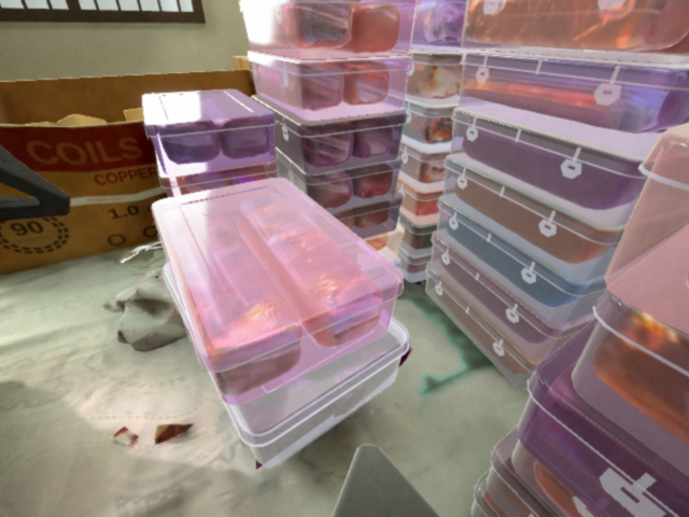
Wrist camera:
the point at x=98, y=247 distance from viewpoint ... 18 inches.
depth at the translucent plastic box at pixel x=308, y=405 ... 6 inches.
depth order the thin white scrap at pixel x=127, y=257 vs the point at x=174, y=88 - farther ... The point at x=174, y=88.
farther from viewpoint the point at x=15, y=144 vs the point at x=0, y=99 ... The point at x=0, y=99.
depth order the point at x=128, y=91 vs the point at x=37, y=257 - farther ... The point at x=128, y=91.
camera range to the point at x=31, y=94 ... 25 inches.
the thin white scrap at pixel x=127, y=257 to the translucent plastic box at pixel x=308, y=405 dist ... 17 inches.
